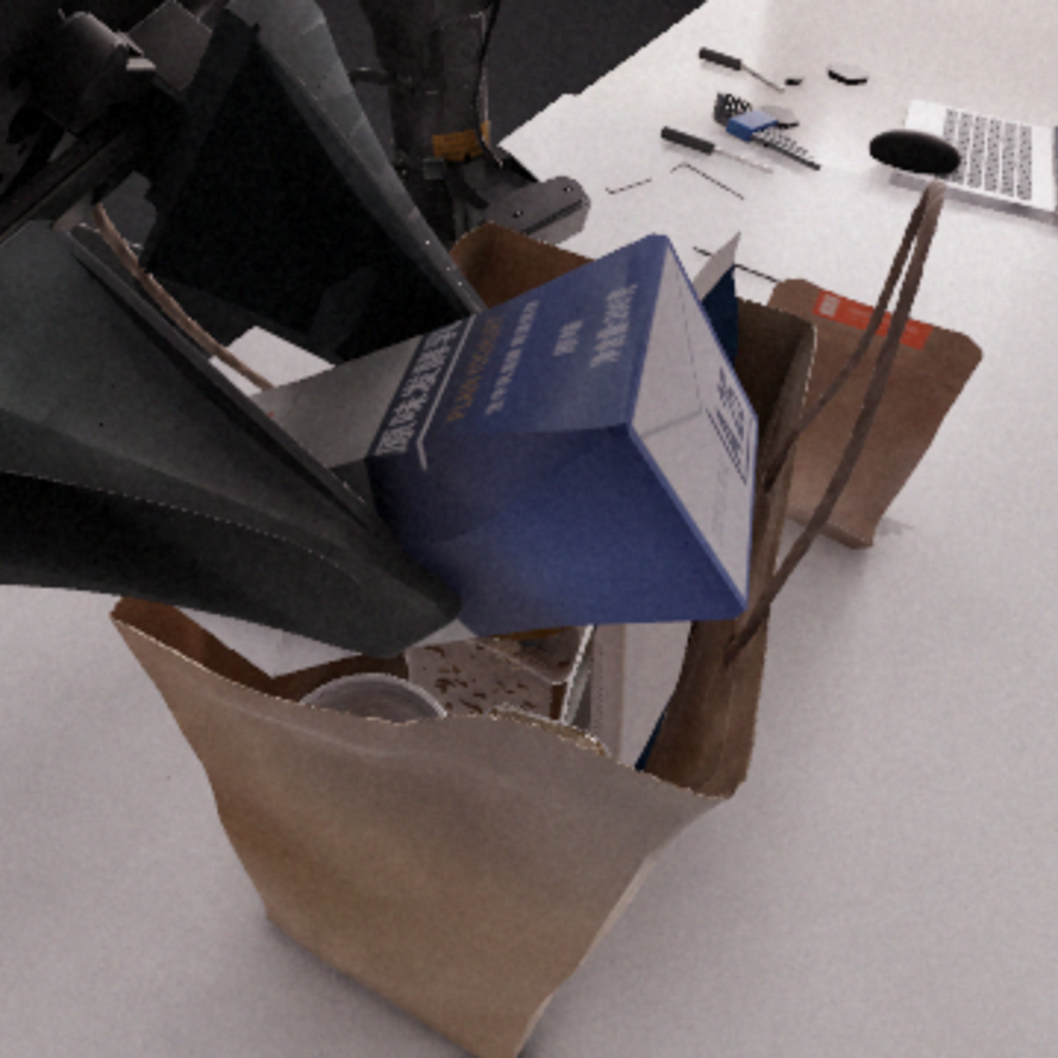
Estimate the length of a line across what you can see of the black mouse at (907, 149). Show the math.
Real size ~ 9.9 cm
Opposite edges: (870, 143), (960, 158)
Size in the image = sqrt((960 - 870)**2 + (158 - 143)**2) = 91 px
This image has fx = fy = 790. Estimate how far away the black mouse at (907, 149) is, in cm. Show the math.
Distance = focal length * real size / size in the image = 790 * 9.9 / 91 = 85.9 cm
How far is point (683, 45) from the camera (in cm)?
118.1
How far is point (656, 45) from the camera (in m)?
1.174
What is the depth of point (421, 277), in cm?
13.3
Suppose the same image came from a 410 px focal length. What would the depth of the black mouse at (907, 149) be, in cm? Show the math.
Distance = focal length * real size / size in the image = 410 * 9.9 / 91 = 44.6 cm
